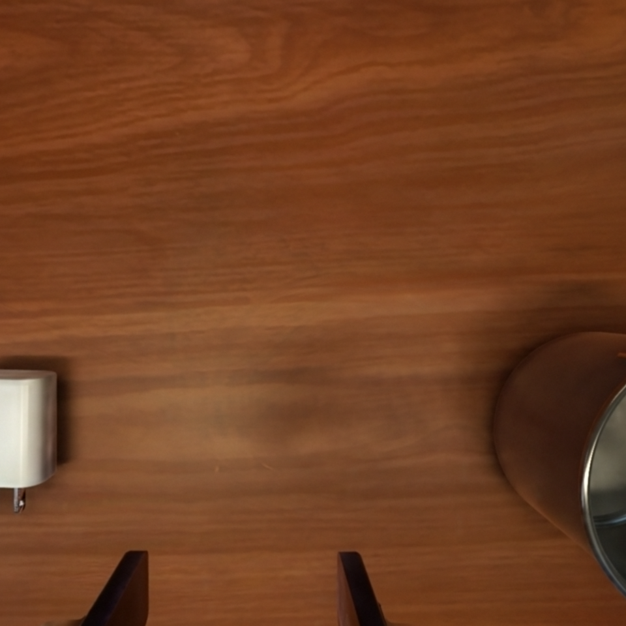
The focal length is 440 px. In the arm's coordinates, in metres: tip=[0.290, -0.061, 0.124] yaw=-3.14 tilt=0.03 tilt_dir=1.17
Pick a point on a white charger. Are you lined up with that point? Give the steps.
White charger: pixel (8, 452)
Spot straight below the gripper: (257, 476)
Error right in the image ≈ -0.107 m
Error up in the image ≈ 0.020 m
Image right, in the arm's axes = (cos(yaw), sin(yaw)) = (cos(-3.14), sin(-3.14)) = (-1.000, -0.002)
Image up, in the arm's axes = (-sin(yaw), cos(yaw)) = (0.002, -1.000)
Move = error right · image right + error up · image up = -0.107 · (-1.000, -0.002) + 0.020 · (0.002, -1.000) = (0.107, -0.020) m
New position = tip + move = (0.290, -0.061) + (0.107, -0.020) = (0.397, -0.081) m
Length of the move = √(0.107² + (-0.020)²) = 0.109 m
Lined up (within 0.02 m)? 0.109 ≥ 0.02, so no
